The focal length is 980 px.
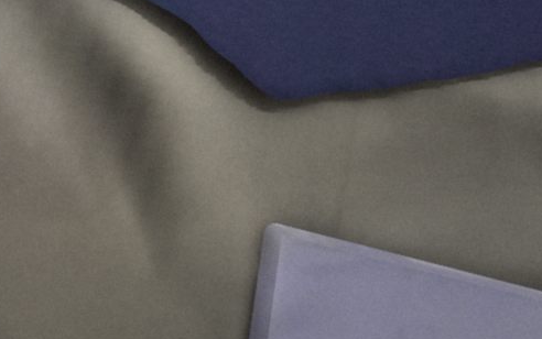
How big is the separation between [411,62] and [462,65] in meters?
0.023

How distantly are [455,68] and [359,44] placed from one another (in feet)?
0.139

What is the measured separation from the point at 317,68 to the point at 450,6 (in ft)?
0.206

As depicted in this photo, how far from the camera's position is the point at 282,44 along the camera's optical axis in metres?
0.361

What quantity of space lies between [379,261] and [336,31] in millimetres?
88

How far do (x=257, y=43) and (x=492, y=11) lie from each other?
102mm

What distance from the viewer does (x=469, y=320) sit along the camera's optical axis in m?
0.381

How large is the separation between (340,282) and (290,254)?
0.023m

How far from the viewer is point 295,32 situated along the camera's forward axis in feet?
1.192

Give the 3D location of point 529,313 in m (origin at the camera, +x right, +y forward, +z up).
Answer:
(0.102, 0.391, -0.057)

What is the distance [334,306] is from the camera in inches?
14.26

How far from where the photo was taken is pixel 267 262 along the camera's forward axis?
36.0cm

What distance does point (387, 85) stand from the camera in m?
0.378

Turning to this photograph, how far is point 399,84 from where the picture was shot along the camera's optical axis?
0.380m

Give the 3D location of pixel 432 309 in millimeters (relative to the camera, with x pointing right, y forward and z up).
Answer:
(61, 376, -53)

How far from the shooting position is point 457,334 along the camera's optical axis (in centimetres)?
37.9

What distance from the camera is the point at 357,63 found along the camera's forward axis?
373mm

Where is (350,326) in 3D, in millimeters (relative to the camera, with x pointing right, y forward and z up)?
(29, 364, -58)
